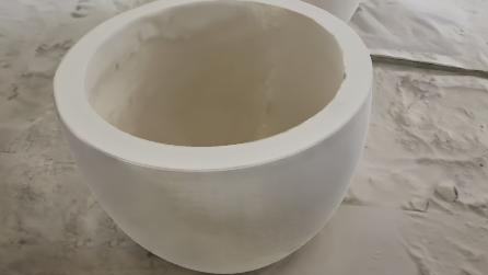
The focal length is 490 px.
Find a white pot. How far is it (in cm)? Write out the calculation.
Pixel: (172, 152)
Endpoints: (64, 136), (366, 136)
Span in the image = 366 − 64 = 302 px
True span ≈ 19.1 cm
Depth = focal length × true span / span in the image = 490 × 19.1 / 302 = 31.0 cm
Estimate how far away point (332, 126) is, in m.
0.299
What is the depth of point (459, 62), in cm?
61.5
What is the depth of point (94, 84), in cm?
37.0
